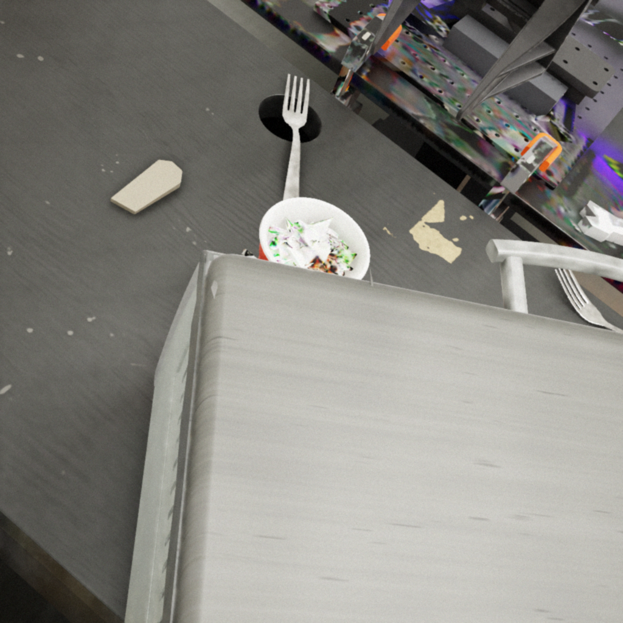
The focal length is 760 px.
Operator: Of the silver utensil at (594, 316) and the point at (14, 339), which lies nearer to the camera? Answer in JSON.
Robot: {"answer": "point at (14, 339)"}
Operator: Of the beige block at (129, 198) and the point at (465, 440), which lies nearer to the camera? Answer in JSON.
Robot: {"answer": "point at (465, 440)"}
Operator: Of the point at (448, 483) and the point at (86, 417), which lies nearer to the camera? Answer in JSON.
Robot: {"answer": "point at (448, 483)"}
